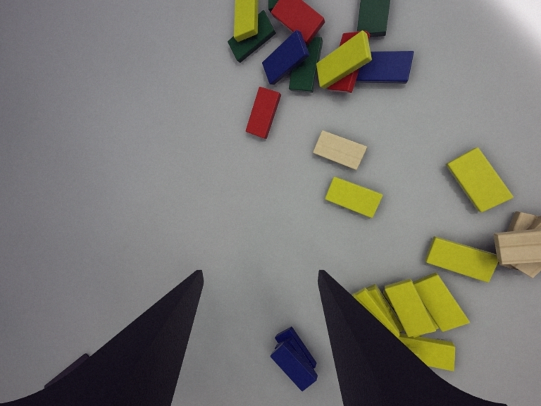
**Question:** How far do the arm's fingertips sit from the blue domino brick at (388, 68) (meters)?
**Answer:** 0.179 meters

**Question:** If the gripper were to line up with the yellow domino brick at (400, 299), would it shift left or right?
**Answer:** right

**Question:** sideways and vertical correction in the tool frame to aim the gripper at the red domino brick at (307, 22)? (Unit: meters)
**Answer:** 0.035 meters right and 0.129 meters up

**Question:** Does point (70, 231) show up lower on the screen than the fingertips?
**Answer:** nope

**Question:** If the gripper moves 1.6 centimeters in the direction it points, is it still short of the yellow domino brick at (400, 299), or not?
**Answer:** yep

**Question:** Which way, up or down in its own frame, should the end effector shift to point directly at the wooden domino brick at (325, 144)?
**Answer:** up

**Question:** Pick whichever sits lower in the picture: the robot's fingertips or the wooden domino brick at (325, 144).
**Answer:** the robot's fingertips

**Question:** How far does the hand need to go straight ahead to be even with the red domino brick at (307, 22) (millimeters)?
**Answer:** 145 millimeters

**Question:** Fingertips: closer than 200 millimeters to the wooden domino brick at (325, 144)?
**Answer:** yep

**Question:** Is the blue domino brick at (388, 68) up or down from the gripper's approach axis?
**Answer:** up

